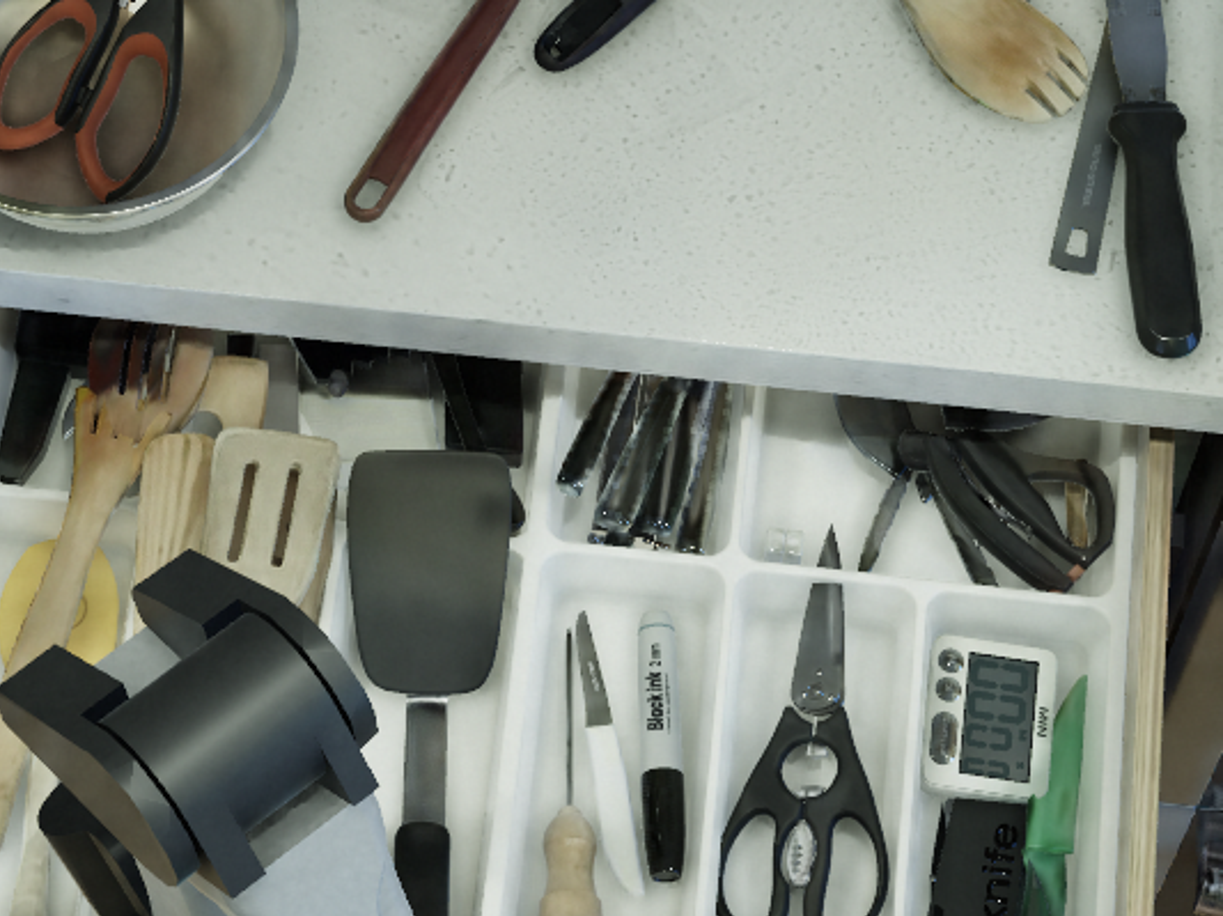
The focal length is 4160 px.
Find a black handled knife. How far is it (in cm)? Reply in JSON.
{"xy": [1159, 205], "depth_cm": 193.2}
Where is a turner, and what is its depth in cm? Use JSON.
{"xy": [404, 531], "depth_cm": 199.0}
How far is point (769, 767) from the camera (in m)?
1.965
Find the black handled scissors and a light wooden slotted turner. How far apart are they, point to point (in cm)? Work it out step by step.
Black handled scissors: pixel (822, 620), depth ≈ 198.4 cm
Light wooden slotted turner: pixel (297, 448), depth ≈ 198.7 cm
Offset in the image plane ≈ 26.4 cm
Depth offset = 198.7 − 198.4 = 0.3 cm
Distance = √(offset in the image plane² + depth offset²) = √(26.4² + 0.3²) = 26.4 cm
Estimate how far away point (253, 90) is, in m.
1.950
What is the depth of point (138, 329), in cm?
200.7
